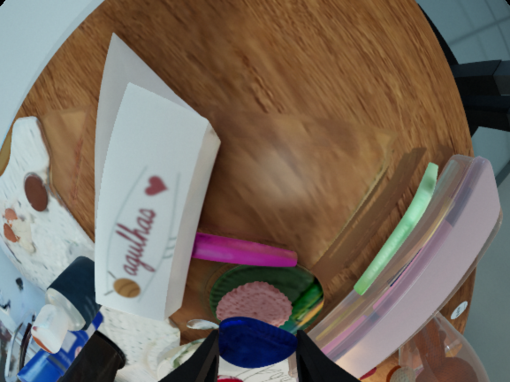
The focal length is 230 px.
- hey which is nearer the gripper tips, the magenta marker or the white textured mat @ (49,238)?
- Closest is the magenta marker.
